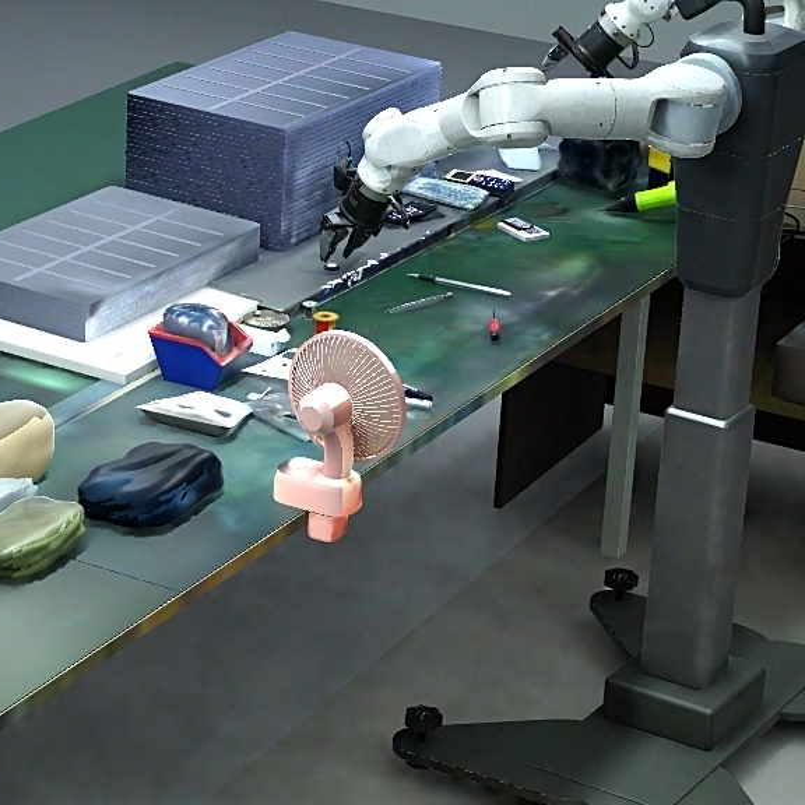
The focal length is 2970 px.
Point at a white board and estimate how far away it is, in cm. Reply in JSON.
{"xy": [129, 362], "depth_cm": 450.5}
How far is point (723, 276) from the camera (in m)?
4.768
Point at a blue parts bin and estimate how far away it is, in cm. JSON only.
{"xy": [194, 365], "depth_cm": 448.0}
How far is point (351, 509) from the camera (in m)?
4.090
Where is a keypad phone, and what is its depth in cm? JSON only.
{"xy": [498, 183], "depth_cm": 531.6}
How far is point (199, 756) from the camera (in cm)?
507.3
